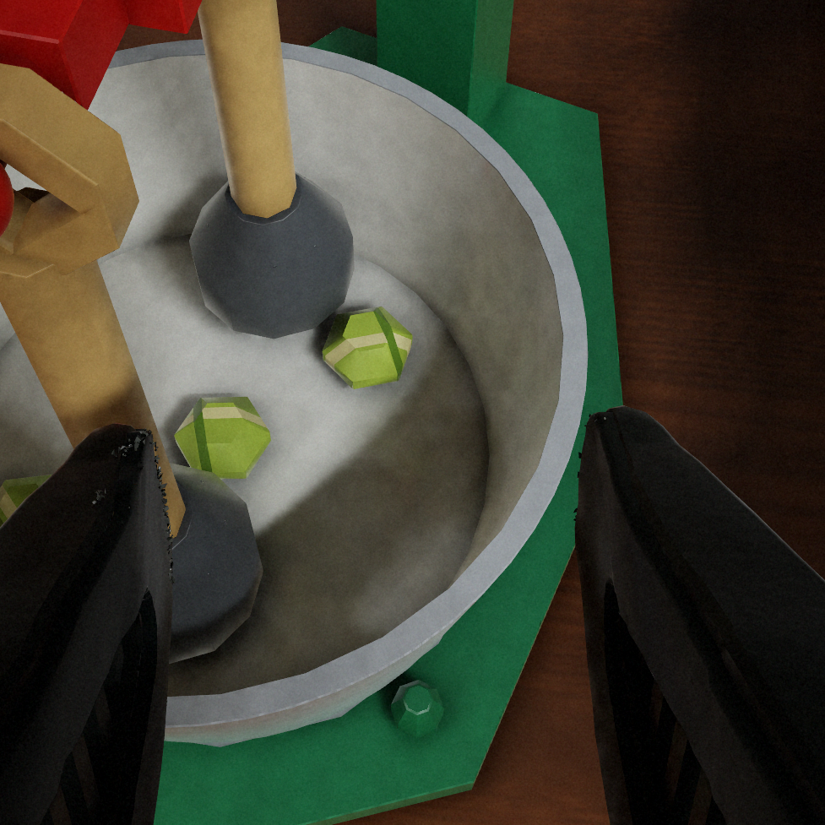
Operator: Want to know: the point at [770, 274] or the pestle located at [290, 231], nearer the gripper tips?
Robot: The pestle located at [290, 231].
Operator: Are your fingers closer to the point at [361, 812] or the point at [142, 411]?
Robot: The point at [142, 411].
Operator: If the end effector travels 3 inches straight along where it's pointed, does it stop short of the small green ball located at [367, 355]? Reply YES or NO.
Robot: YES.
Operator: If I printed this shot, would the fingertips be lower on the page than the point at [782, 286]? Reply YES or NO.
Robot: YES.
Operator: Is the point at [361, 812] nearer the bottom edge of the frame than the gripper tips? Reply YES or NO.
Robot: YES.
